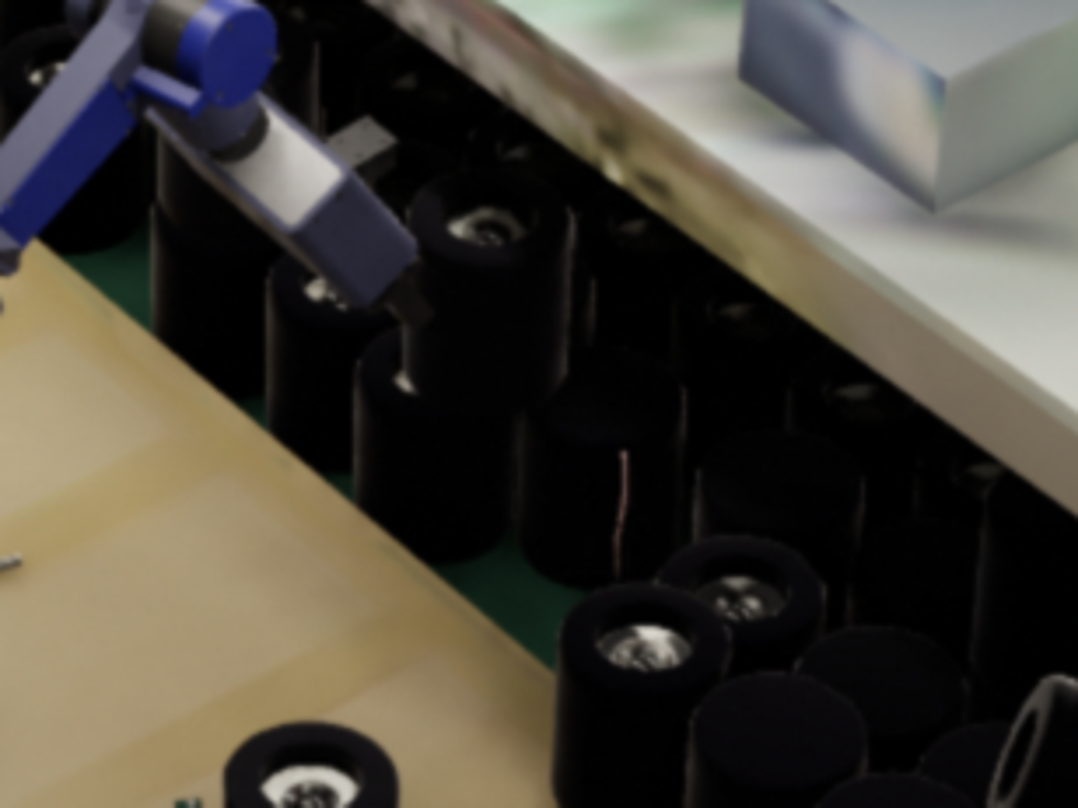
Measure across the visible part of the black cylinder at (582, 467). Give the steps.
True span ~ 8.8 cm
Edges: (518, 465), (682, 471)
Span in pixels = sqrt((682 - 518)**2 + (471 - 465)**2) = 164 px
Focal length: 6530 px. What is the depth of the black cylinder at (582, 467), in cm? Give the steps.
Depth = focal length * true span / span in pixels = 6530 * 8.8 / 164 = 350.4 cm
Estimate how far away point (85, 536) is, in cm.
352.8
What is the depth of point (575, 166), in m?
3.694
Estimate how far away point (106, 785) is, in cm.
337.0
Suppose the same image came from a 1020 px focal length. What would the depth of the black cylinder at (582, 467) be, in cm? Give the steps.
Depth = focal length * true span / span in pixels = 1020 * 8.8 / 164 = 54.7 cm
